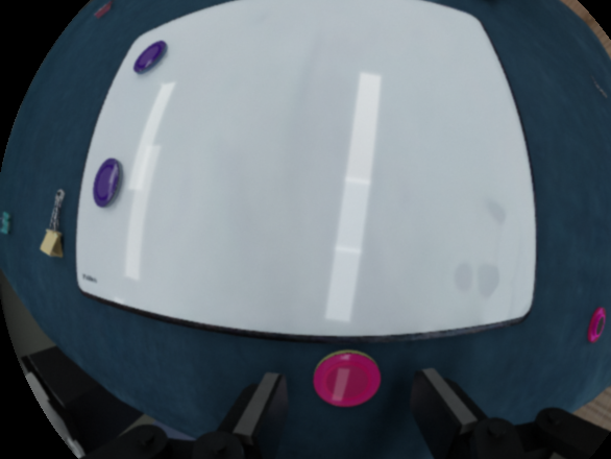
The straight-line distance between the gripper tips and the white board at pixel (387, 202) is three inches.
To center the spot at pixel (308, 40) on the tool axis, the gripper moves one inch to the left and seven inches up.
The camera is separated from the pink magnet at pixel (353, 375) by four inches.
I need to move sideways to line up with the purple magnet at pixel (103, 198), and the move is six inches to the left.
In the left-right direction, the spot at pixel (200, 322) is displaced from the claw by three inches to the left.
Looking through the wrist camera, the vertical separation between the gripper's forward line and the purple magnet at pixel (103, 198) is three inches up.
